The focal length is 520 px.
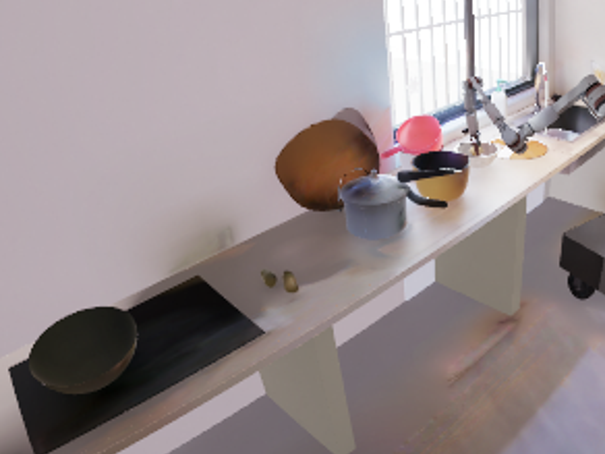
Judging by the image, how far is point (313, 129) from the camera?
1.924 metres

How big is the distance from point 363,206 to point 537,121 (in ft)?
2.626

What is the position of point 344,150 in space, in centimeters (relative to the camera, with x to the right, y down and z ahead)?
(16.6, -30.1, 200.7)

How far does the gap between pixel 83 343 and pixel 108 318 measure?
11.3cm

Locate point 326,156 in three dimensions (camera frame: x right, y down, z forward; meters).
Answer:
(0.090, -0.270, 1.969)

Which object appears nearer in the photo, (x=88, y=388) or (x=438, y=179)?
(x=88, y=388)

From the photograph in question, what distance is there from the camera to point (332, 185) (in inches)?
78.89

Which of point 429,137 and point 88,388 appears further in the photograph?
point 429,137

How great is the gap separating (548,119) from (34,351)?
1967 mm

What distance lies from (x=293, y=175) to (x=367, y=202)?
33.6cm

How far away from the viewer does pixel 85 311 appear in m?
1.478

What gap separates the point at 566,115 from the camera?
114.08 inches

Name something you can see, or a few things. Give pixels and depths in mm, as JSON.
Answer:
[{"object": "wok", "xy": [73, 349], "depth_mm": 1435}, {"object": "pink plastic container", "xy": [419, 137], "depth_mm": 2300}, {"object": "large brown disc", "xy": [307, 179], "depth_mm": 1945}]

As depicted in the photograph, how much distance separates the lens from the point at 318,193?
1977 millimetres

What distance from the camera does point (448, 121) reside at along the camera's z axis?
256.8 cm

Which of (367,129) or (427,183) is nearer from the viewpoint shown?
(427,183)

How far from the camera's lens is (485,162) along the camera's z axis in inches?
84.72

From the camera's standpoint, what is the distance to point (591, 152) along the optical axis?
2556 mm
